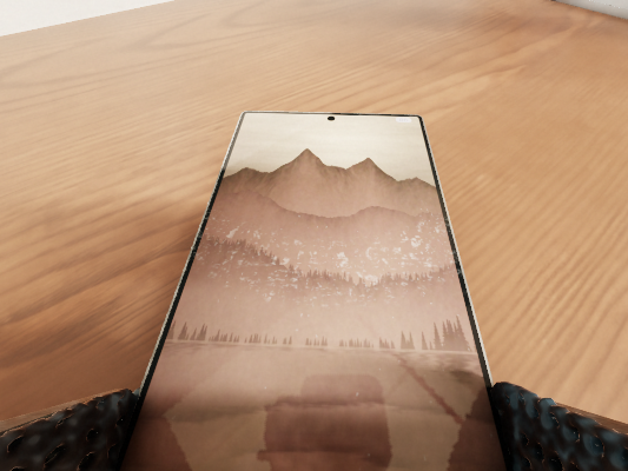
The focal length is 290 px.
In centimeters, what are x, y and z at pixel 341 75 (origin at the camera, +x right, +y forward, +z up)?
(2.3, 24.0, 13.2)

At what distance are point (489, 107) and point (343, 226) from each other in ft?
0.63

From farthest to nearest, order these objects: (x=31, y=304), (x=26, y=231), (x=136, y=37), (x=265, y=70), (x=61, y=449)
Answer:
(x=136, y=37)
(x=265, y=70)
(x=26, y=231)
(x=31, y=304)
(x=61, y=449)

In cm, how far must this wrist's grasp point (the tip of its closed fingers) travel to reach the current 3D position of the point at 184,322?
3.8

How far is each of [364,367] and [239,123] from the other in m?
0.10

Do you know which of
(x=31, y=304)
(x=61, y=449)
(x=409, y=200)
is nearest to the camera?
(x=61, y=449)

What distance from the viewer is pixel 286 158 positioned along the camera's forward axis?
10.9 centimetres

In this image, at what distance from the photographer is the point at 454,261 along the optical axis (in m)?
0.08

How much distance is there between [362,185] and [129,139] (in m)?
0.17

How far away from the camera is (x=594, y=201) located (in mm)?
153

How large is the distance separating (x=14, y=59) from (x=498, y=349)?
16.09 inches

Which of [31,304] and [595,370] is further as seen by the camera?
[31,304]

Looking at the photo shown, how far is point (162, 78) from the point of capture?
24.0 centimetres

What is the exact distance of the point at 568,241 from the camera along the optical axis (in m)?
0.14

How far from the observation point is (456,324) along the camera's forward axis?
0.07m

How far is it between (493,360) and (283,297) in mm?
87

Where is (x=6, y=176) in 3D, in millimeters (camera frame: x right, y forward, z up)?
(-173, 173, 34)

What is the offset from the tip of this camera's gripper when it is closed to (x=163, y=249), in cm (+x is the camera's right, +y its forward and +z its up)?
(-7.1, 7.5, 3.3)

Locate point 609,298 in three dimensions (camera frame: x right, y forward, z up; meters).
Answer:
(0.128, 0.120, -0.027)

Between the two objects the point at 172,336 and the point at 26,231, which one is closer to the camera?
the point at 172,336

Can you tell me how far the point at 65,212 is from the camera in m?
0.16

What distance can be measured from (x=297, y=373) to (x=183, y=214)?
11.5 centimetres

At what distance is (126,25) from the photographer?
1.006ft

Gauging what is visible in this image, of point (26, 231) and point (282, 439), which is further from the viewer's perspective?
point (26, 231)

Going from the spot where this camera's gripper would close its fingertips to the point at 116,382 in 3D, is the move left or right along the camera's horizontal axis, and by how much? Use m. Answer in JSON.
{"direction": "left", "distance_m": 0.070}

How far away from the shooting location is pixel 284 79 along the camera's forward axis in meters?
0.24

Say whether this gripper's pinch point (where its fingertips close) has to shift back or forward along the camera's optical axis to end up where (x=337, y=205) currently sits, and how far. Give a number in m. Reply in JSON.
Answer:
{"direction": "forward", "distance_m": 0.029}
